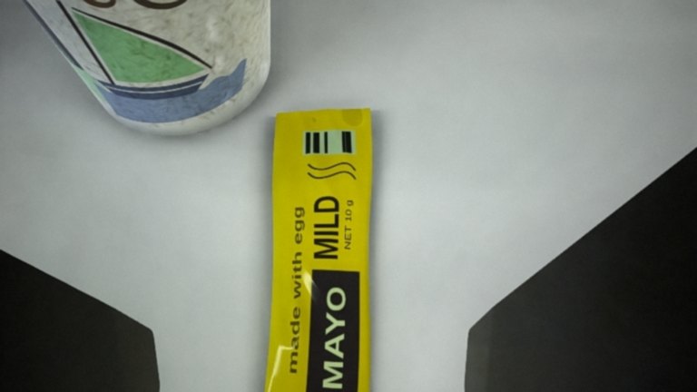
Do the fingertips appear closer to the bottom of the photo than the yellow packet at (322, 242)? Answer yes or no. Yes
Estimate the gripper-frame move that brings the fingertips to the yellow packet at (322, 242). Left by 1 mm, then down by 13 mm, then forward by 72 mm
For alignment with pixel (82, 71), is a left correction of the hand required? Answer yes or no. Yes
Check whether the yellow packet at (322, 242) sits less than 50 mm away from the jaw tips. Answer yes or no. No
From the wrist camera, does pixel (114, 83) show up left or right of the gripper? Left
